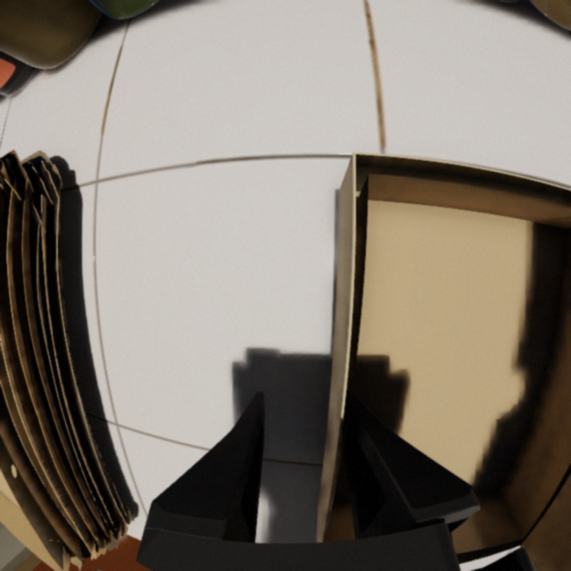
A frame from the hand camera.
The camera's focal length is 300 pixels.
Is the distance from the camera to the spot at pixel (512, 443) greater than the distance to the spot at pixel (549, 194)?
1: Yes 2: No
1
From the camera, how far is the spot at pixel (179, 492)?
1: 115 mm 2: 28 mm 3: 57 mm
3
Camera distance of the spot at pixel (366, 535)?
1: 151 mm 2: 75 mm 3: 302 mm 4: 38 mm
2
